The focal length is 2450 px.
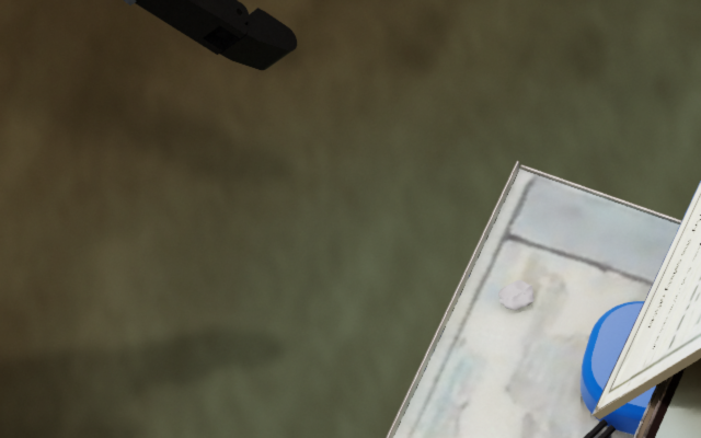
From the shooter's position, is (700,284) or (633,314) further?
(633,314)

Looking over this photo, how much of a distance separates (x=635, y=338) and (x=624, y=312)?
56.6 cm

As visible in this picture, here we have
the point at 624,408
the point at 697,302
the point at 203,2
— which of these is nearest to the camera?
the point at 697,302

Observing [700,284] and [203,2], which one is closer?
[700,284]

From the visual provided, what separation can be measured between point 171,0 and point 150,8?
2.1cm

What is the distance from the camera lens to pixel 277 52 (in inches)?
82.29

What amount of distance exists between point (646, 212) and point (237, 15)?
27.22 inches

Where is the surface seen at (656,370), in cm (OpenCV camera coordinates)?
(9.6, 4.8, 76.8)

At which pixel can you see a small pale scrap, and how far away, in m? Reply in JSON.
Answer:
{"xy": [513, 297], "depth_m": 1.414}

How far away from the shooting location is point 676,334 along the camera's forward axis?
771 millimetres

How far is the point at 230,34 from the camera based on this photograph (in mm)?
2075

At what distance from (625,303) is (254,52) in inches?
30.20

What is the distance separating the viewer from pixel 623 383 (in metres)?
0.796

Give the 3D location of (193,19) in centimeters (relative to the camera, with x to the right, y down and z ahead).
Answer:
(-13.2, -16.8, 205.1)

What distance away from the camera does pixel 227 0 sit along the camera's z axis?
2.061 metres

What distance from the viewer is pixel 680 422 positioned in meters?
0.781

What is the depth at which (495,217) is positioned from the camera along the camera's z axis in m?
1.446

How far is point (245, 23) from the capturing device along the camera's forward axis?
2.072 meters
